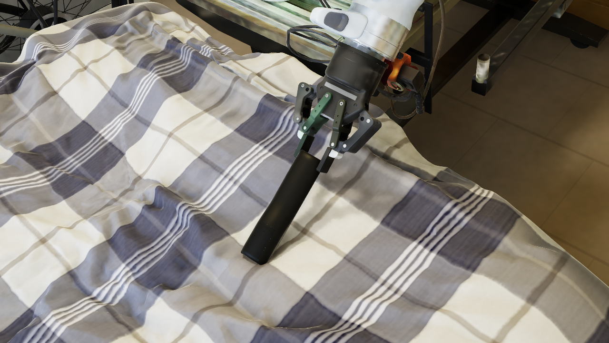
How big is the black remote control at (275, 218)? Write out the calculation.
Actual span ≈ 16.9 cm
Edge pixels: (252, 260), (313, 155)
Span in the image = sqrt((313 - 252)^2 + (260 - 155)^2) = 121 px
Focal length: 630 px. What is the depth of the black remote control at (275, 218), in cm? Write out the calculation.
Distance from the camera = focal length * actual span / span in the image = 630 * 16.9 / 121 = 88.0 cm
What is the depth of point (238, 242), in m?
0.927
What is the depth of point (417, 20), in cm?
116.1
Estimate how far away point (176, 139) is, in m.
1.075
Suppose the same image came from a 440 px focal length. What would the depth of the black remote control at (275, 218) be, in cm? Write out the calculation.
Distance from the camera = focal length * actual span / span in the image = 440 * 16.9 / 121 = 61.5 cm
